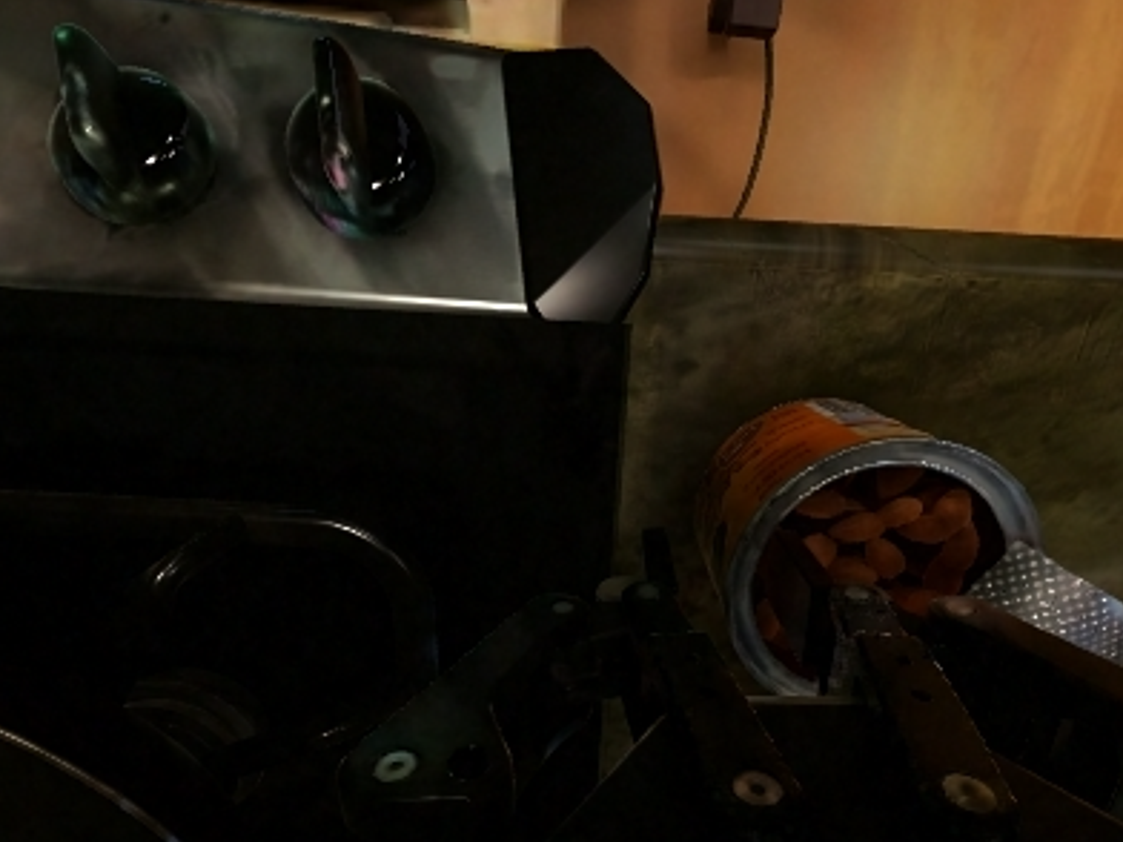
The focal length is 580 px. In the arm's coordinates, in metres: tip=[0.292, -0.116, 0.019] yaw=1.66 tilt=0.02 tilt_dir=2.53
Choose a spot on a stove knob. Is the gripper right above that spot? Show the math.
Stove knob: at (368, 178)
Going straight down, the gripper lands at: (690, 503)
Error right in the image ≈ -0.104 m
Error up in the image ≈ 0.108 m
Image right, in the arm's axes = (cos(yaw), sin(yaw)) = (cos(1.66), sin(1.66)) = (-0.089, 0.996)
Image up, in the arm's axes = (-sin(yaw), cos(yaw)) = (-0.996, -0.089)
Move = error right × image right + error up × image up = -0.104 × (-0.089, 0.996) + 0.108 × (-0.996, -0.089) = (-0.098, -0.113) m
Goal = tip + move = (0.292, -0.116) + (-0.098, -0.113) = (0.194, -0.229) m
Length of the move = √((-0.098)² + (-0.113)²) = 0.150 m
Lined up (within 0.02 m)? 0.150 ≥ 0.02, so no
